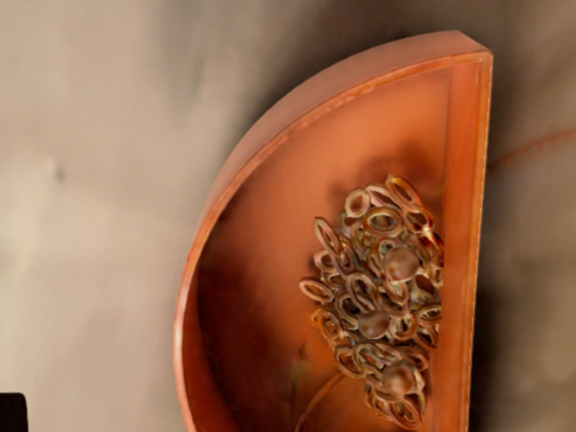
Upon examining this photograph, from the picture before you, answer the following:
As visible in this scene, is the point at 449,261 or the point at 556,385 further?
the point at 556,385

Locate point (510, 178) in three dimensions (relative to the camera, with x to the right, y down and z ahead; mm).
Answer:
(40, -7, 149)

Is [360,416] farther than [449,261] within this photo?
Yes

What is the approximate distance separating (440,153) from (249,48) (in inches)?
1.49

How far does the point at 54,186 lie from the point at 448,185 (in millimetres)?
71

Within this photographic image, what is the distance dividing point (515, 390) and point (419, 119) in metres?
0.06

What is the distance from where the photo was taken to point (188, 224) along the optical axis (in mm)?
153

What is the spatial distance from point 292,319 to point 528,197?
49 mm

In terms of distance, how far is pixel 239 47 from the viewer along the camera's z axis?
0.14m

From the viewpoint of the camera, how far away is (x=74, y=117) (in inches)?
5.79

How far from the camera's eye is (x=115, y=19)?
142 millimetres

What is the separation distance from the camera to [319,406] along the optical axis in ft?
0.53

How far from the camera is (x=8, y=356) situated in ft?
0.53

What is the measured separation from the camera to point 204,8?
0.14 metres

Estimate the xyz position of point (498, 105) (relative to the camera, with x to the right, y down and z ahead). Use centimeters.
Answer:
(3.7, -1.9, 14.4)

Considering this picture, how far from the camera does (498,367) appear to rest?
16.1 cm

